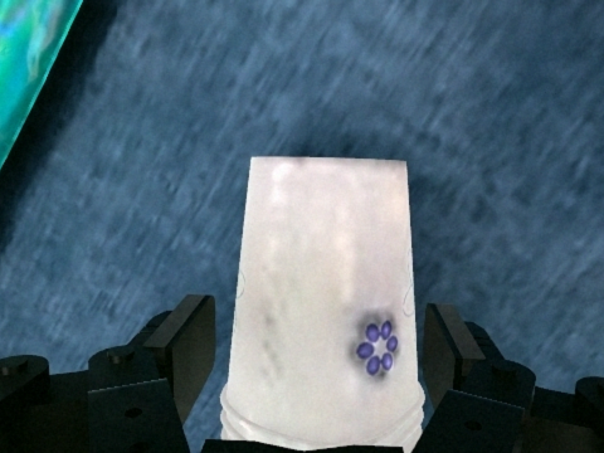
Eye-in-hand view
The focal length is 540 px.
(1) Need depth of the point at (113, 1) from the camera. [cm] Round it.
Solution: Estimated at 20 centimeters.
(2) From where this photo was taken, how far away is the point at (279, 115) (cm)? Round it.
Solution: Approximately 20 centimeters.
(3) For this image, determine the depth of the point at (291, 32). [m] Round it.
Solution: Looks like 0.19 meters.
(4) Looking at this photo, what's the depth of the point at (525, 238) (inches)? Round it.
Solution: Roughly 8 inches from the viewpoint.
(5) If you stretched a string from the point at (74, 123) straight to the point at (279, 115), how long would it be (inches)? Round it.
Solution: 3 inches or so.
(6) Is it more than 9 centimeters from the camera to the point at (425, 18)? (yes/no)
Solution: Yes.
